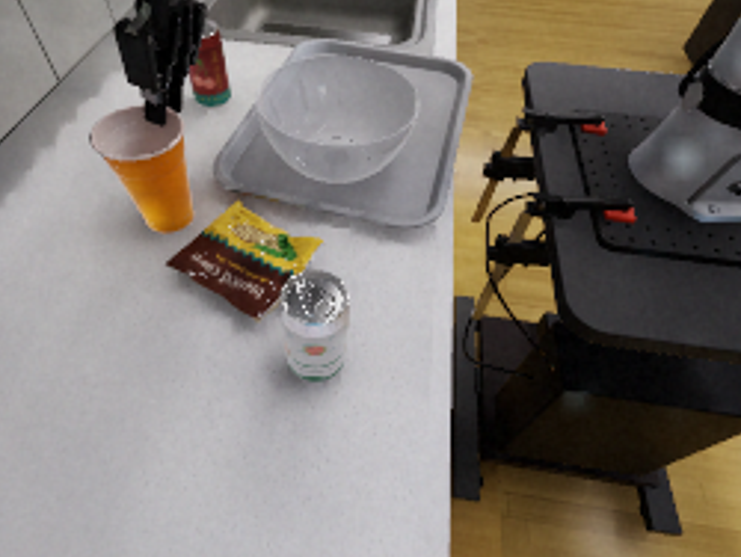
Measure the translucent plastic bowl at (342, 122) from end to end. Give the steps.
True size ≈ 19.8 cm
Opposite edges: (260, 119), (414, 119)
Apparent size = 414 − 260 = 154 px
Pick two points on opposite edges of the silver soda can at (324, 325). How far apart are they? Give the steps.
True size ≈ 5.2 cm
Opposite edges: (282, 325), (349, 325)
Apparent size = 349 − 282 = 67 px
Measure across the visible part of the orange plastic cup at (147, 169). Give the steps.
True size ≈ 7.4 cm
Opposite edges: (125, 185), (183, 144)
Apparent size = √((183 − 125)² + (185 − 144)²) = 71 px
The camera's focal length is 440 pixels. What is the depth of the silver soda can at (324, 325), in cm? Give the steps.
Distance = focal length × true size ÷ apparent size = 440 × 5.2 ÷ 67 = 34.1 cm
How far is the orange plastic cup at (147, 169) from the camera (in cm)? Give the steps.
Distance = focal length × true size ÷ apparent size = 440 × 7.4 ÷ 71 = 45.9 cm
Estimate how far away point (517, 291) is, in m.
1.551
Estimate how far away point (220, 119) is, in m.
0.656
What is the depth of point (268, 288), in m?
0.447
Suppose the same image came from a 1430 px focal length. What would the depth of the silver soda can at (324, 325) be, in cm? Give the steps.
Distance = focal length × true size ÷ apparent size = 1430 × 5.2 ÷ 67 = 111.0 cm
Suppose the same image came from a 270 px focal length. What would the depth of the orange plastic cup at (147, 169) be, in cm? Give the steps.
Distance = focal length × true size ÷ apparent size = 270 × 7.4 ÷ 71 = 28.1 cm
